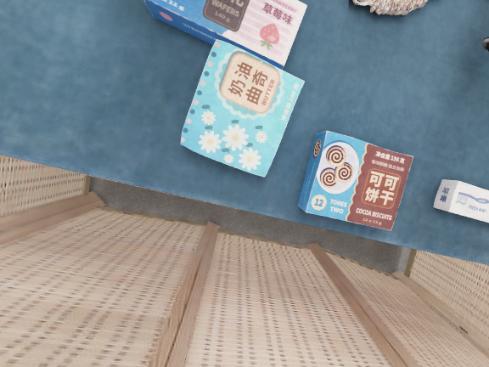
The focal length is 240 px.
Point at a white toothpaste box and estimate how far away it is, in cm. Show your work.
Location: (462, 202)
Edges: (480, 220), (488, 190)
Size in the image = √((488 - 480)² + (220 - 190)²) = 31 px
True size ≈ 6.0 cm
Depth = focal length × true size / size in the image = 240 × 6.0 / 31 = 46.5 cm
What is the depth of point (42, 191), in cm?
76.7
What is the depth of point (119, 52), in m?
0.371
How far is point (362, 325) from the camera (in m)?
0.658
